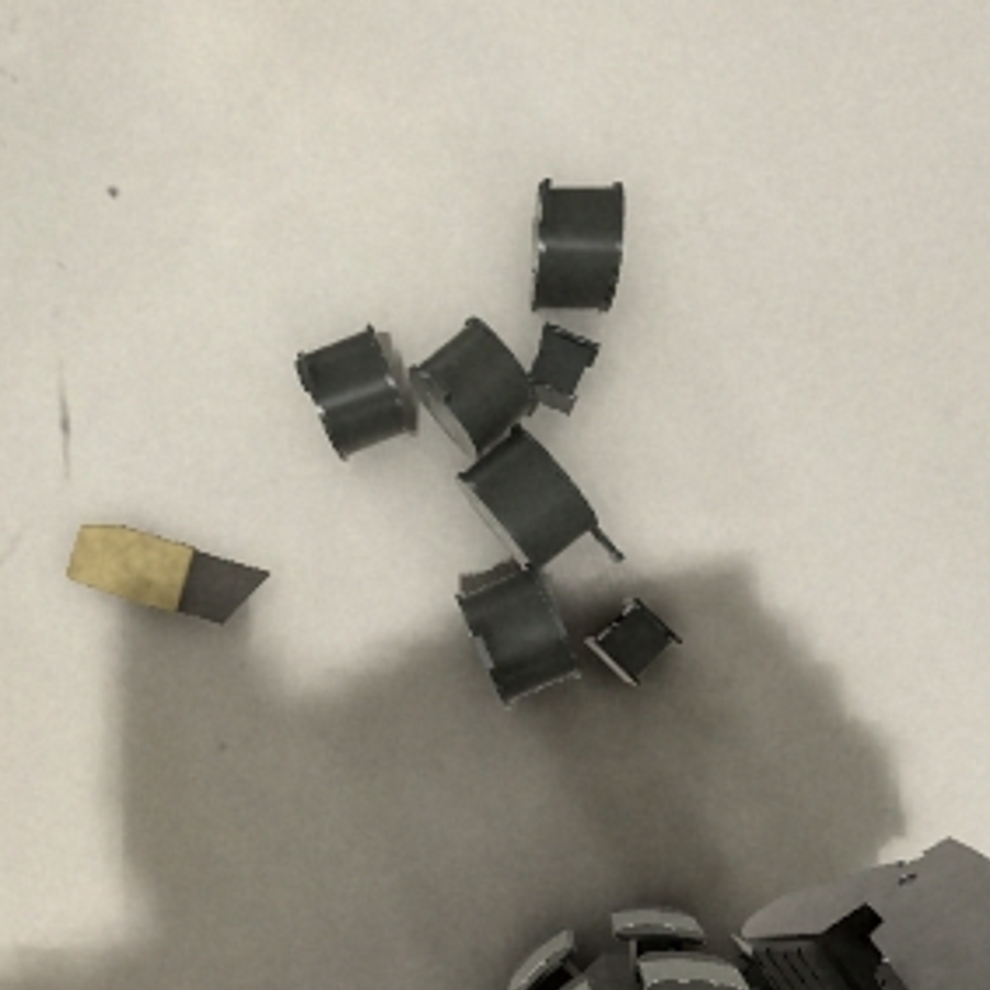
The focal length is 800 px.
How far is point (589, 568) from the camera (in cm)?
22.0
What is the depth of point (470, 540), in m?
0.223
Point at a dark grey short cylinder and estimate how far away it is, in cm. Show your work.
Location: (582, 246)
Endpoints: (532, 246), (622, 250)
Size in pixels = √((622 - 532)² + (250 - 246)²) = 90 px
True size ≈ 2.2 cm
Depth = focal length · true size / size in pixels = 800 · 2.2 / 90 = 19.6 cm
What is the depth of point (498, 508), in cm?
19.4
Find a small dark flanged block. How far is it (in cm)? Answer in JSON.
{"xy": [627, 631], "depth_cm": 20.5}
